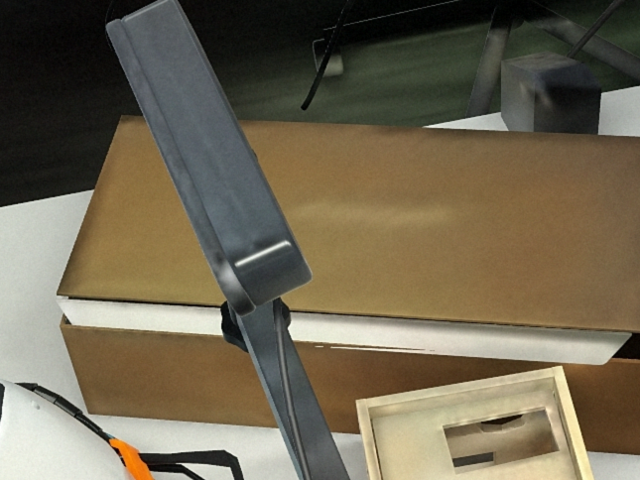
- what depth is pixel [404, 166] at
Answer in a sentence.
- I'd say 46.2 inches.
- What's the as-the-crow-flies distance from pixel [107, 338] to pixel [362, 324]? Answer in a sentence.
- I'd say 7.4 inches.
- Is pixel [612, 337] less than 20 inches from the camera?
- No
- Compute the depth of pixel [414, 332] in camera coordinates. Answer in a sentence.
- The camera is 42.2 inches from pixel [414, 332].
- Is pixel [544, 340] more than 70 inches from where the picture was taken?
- No
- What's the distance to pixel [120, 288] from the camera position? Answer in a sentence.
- Its depth is about 43.6 inches.
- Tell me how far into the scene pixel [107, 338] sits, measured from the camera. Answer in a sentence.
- I'd estimate 44.4 inches.
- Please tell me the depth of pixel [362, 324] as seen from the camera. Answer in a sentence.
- I'd estimate 42.4 inches.
